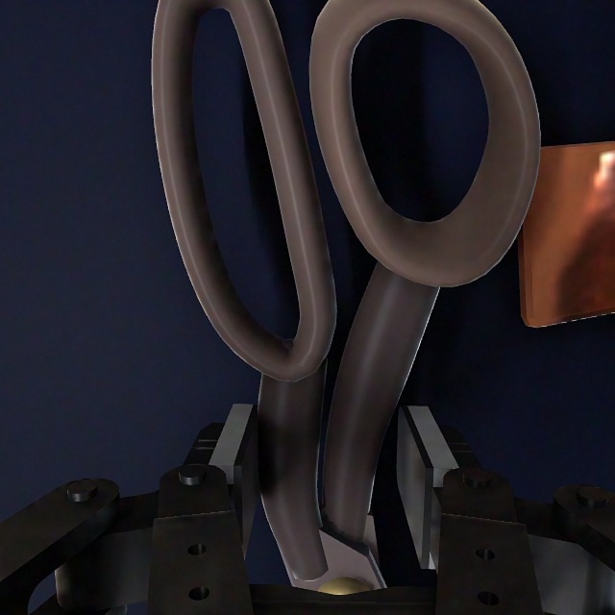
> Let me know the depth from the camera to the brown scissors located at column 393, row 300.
about 13.4cm
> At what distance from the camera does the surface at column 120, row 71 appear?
about 16.2cm
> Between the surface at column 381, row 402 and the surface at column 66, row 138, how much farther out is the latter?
about 2.4cm
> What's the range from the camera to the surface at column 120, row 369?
about 17.8cm
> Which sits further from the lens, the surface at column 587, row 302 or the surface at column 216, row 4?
the surface at column 587, row 302
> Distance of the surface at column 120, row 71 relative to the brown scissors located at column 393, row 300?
about 9.7cm
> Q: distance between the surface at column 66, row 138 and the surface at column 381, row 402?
about 11.1cm
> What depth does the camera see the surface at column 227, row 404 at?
about 18.0cm
